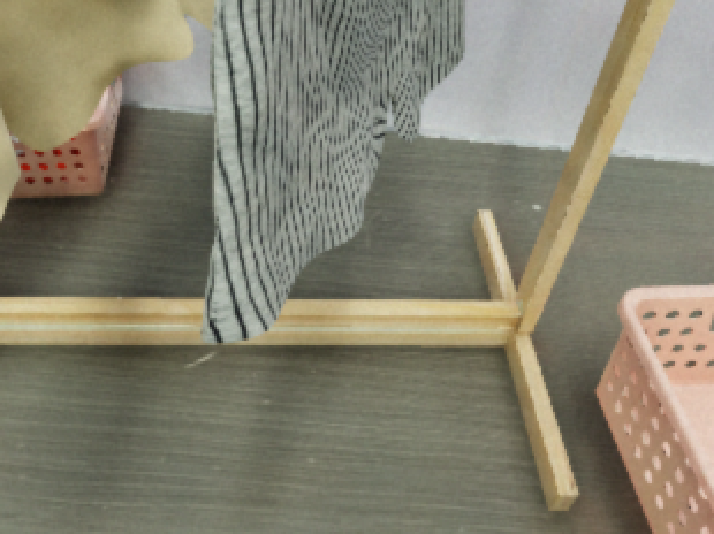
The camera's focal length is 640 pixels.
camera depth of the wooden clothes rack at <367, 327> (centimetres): 47.8
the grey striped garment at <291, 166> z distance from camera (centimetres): 22.0
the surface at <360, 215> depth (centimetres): 30.3
